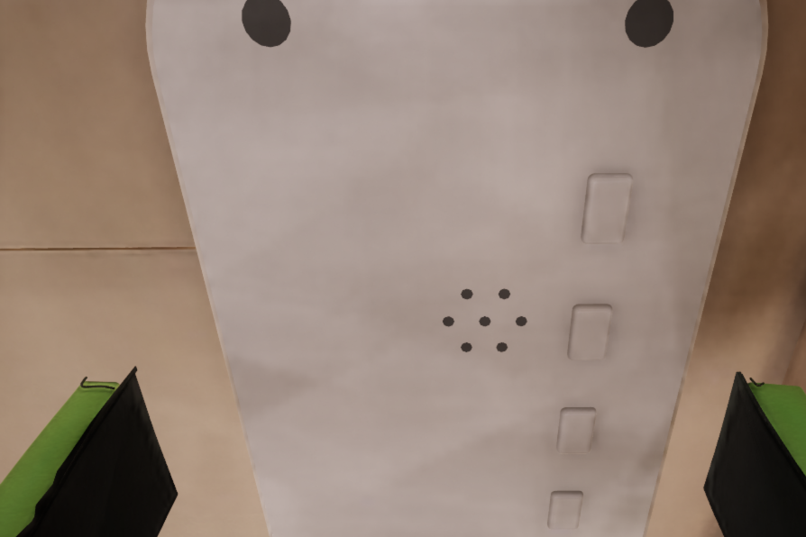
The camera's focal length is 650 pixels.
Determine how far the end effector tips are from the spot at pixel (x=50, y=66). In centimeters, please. around 9.6 cm
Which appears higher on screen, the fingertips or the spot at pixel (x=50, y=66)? the spot at pixel (x=50, y=66)
